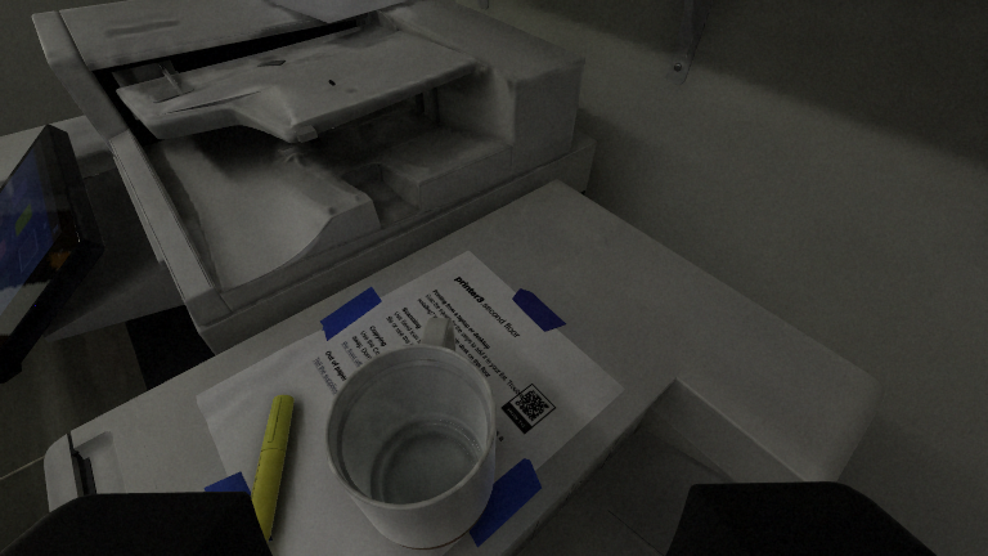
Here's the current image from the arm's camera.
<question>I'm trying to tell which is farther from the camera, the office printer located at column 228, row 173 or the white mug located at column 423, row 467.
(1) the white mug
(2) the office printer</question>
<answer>2</answer>
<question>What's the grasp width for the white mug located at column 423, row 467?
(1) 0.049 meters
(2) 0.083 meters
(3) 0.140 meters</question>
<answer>2</answer>
